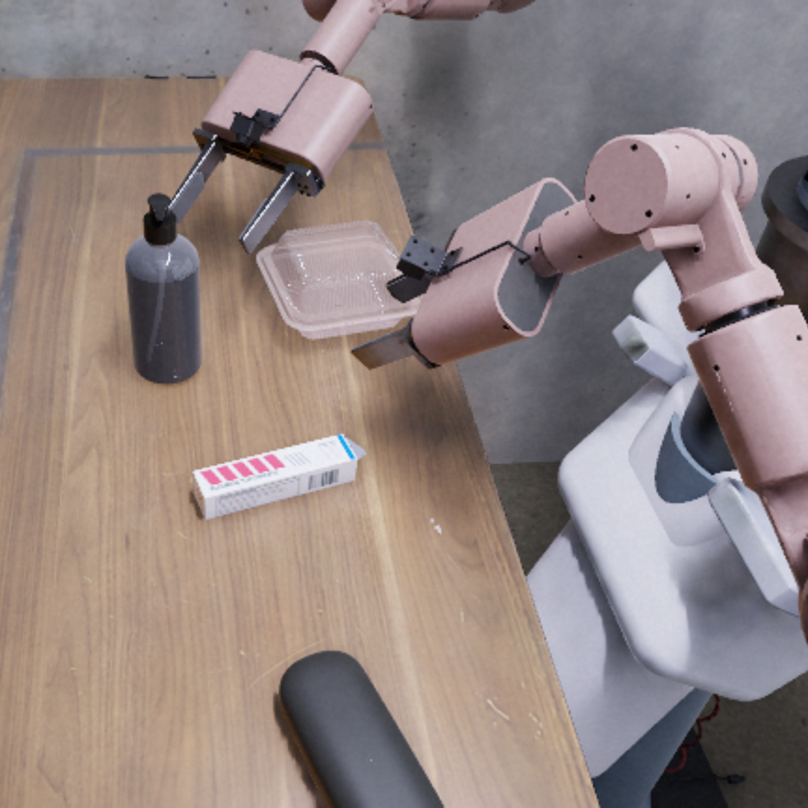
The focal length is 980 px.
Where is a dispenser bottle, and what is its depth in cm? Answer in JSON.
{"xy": [156, 356], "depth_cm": 95.9}
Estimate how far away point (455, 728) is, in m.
0.721
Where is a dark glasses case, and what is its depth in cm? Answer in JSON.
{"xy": [365, 752], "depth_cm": 66.4}
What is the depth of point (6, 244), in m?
1.163
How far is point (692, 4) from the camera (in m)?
1.496
